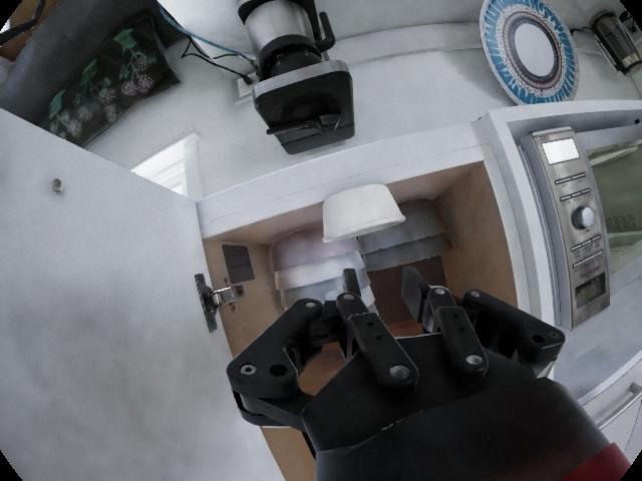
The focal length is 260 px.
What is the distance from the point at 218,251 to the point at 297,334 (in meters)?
0.278

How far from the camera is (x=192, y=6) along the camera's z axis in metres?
0.376

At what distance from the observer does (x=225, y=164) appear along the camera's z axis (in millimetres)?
698

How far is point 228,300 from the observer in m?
0.309

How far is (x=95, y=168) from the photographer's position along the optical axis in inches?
5.33

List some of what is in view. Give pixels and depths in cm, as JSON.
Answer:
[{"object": "stacked bowl", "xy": [294, 276], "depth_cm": 42.0}, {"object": "steel coffee carafe", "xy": [270, 36], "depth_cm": 40.7}, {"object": "small white ramekin", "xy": [366, 200], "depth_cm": 24.8}, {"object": "grey bowl", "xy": [426, 246], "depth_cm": 39.9}, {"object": "floral cushion", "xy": [72, 113], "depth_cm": 64.8}]

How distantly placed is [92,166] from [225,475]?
0.282 metres

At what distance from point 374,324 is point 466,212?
331 millimetres

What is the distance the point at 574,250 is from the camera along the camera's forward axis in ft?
0.708

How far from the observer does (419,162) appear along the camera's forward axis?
0.877 feet

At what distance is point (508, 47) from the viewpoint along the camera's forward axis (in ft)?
1.532

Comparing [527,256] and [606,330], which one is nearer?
[527,256]

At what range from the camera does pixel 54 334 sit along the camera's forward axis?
0.258 ft

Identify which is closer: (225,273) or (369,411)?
(369,411)

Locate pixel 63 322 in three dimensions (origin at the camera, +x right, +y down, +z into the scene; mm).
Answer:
(-136, 43, 87)

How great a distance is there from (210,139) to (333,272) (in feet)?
1.918

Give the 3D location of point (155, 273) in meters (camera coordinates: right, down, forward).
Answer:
(-0.140, 0.028, 0.193)

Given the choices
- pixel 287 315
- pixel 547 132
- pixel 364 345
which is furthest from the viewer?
pixel 547 132
